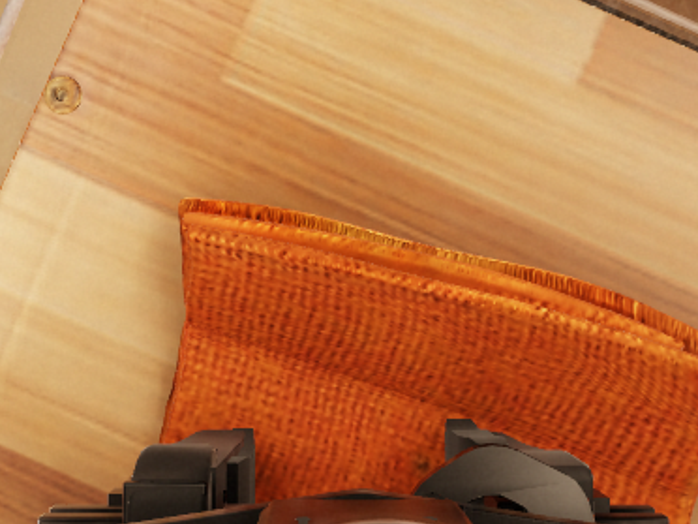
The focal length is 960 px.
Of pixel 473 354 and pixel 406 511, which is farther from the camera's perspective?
pixel 473 354

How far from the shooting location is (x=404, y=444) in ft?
0.64

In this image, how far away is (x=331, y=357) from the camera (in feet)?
0.62

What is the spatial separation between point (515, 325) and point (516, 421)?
0.083 feet

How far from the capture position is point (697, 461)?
0.18 m

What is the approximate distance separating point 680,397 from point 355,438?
62 millimetres

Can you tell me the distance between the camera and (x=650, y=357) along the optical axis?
0.569ft

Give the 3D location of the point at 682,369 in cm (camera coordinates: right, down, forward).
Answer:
(5.9, 1.9, 17.3)

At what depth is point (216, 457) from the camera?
0.16 meters

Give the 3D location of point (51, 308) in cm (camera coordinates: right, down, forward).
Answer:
(-6.3, 1.0, 20.3)

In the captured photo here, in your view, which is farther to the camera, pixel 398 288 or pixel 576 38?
pixel 576 38

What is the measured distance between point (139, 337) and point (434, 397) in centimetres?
6.3

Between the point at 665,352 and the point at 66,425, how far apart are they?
12.1cm

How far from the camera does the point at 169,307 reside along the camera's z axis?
0.666 ft

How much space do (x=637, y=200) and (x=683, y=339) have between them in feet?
0.12

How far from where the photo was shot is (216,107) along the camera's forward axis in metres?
0.20

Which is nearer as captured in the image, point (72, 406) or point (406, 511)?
point (406, 511)

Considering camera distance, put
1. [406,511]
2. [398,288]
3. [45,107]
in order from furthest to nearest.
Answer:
[45,107]
[398,288]
[406,511]

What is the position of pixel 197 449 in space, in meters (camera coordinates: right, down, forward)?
(-0.024, 0.030, 0.154)

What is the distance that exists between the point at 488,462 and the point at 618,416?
5.2cm

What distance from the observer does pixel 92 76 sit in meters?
0.20

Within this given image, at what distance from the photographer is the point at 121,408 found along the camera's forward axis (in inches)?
7.99

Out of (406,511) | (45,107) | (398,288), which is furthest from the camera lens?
(45,107)
